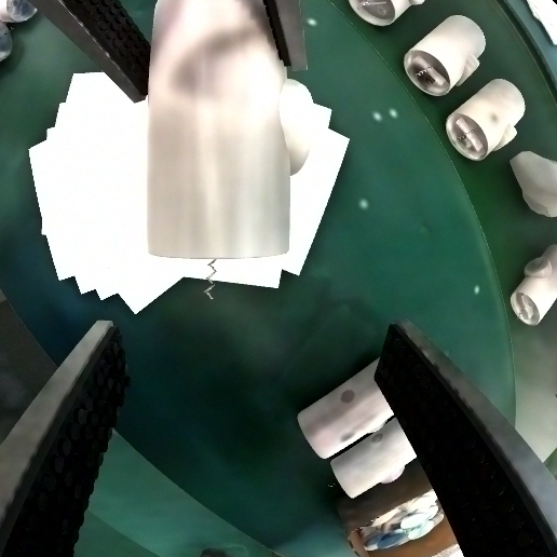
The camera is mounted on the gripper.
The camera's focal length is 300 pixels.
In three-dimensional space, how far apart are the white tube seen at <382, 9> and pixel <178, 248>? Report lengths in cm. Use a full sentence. The distance of the white tube seen at <382, 9> from pixel <178, 248> is about 26.2 cm.
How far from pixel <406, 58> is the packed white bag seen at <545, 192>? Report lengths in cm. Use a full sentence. Measured in 3D, the distance from the packed white bag seen at <545, 192> to pixel <406, 58> is 16.7 cm.
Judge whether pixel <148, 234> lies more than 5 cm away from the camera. yep
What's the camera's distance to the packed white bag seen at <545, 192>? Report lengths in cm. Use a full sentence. In camera coordinates, the packed white bag seen at <545, 192> has a depth of 19.2 cm.
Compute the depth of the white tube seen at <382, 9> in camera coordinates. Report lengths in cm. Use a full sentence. The distance between the lens and the white tube seen at <382, 9> is 16.9 cm.
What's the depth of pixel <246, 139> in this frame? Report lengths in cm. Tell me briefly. The depth of pixel <246, 139> is 6.9 cm.
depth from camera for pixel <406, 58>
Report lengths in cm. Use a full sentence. Relative to the camera, pixel <406, 58> sits at a depth of 19.1 cm.
